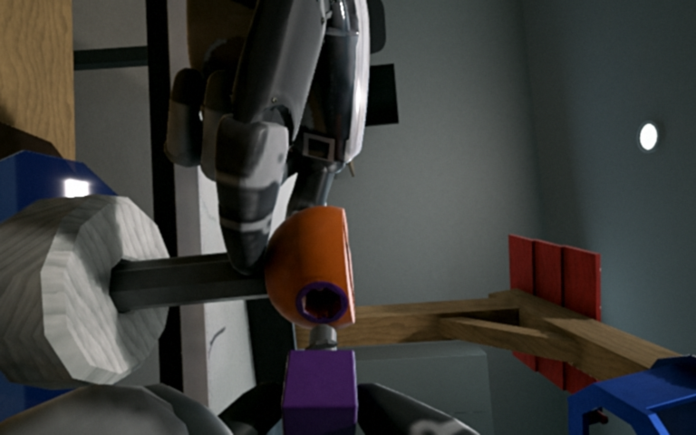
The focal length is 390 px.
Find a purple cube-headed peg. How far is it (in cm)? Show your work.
Location: (327, 394)
Edge pixels: (284, 379), (356, 379)
Size in pixels = 356 - 284 = 72 px
Real size ~ 1.7 cm
Distance = focal length * real size / size in pixels = 390 * 1.7 / 72 = 9.2 cm
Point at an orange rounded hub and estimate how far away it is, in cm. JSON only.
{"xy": [293, 275], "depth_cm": 12.9}
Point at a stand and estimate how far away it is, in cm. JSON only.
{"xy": [546, 335], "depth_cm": 29.3}
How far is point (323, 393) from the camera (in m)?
0.09
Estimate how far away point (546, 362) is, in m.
0.36
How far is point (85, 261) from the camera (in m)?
0.13
